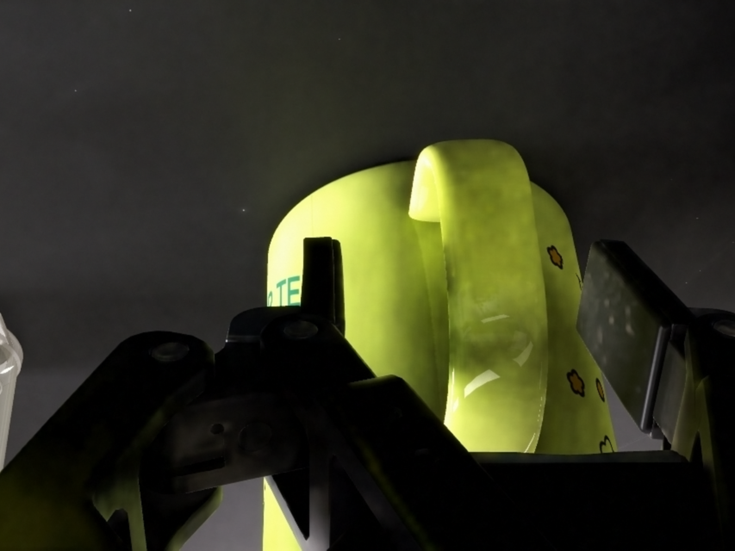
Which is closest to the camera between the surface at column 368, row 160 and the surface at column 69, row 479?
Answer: The surface at column 69, row 479.
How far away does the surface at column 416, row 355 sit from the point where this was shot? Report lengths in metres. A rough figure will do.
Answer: 0.17 m.
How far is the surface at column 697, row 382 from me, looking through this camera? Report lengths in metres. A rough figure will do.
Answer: 0.11 m.
